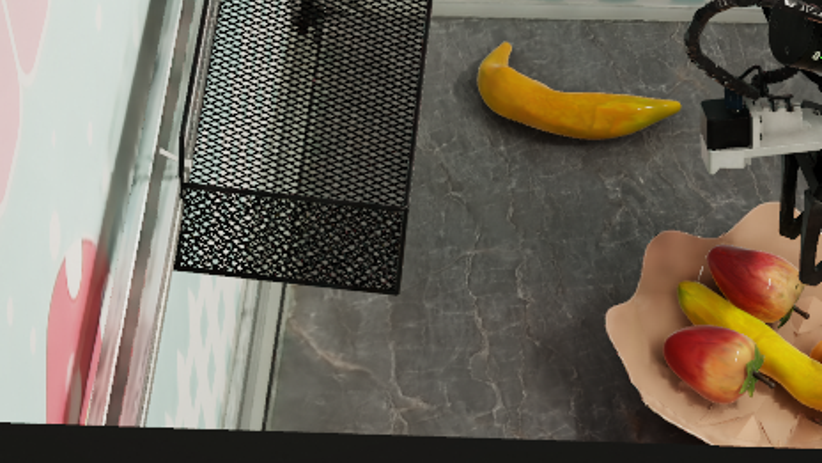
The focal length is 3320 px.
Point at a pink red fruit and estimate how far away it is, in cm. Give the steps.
Location: (748, 281)
Edges: (708, 253), (795, 303)
Size in pixels = √((795 - 708)² + (303 - 253)²) = 100 px
True size ≈ 7.5 cm
Depth = focal length × true size / size in pixels = 3320 × 7.5 / 100 = 249.0 cm
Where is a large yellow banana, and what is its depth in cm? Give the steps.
Location: (502, 91)
Edges: (478, 70), (643, 127)
Size in pixels = √((643 - 478)² + (127 - 70)²) = 175 px
True size ≈ 14.7 cm
Depth = focal length × true size / size in pixels = 3320 × 14.7 / 175 = 278.9 cm
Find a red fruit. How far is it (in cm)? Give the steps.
Location: (714, 376)
Edges: (678, 376), (758, 348)
Size in pixels = √((758 - 678)² + (376 - 348)²) = 85 px
True size ≈ 6.4 cm
Depth = focal length × true size / size in pixels = 3320 × 6.4 / 85 = 250.0 cm
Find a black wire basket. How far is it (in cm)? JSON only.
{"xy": [263, 194], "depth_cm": 211.9}
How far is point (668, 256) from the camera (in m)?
2.548
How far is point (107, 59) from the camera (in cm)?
211.8
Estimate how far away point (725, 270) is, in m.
2.516
